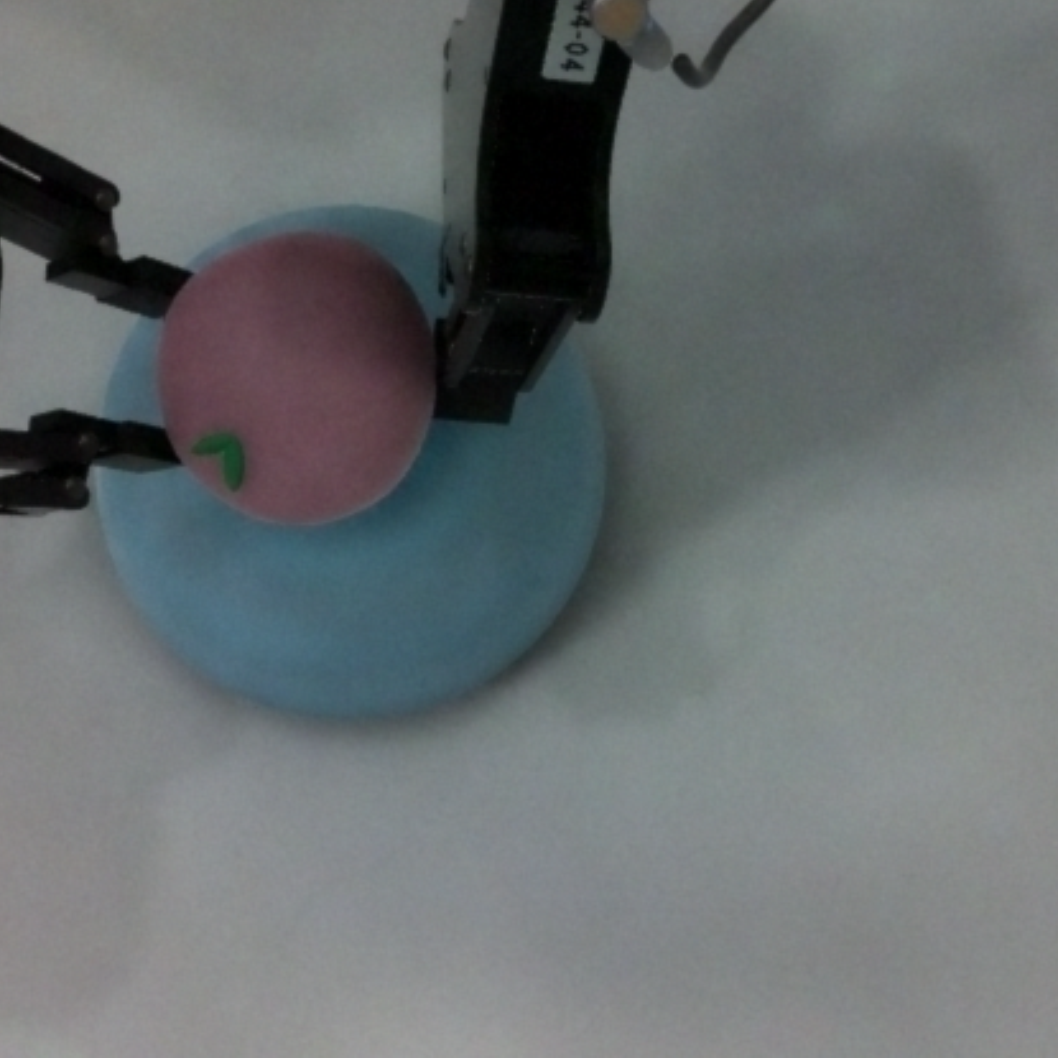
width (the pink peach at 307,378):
2.4 in
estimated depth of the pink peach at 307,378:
12.6 in
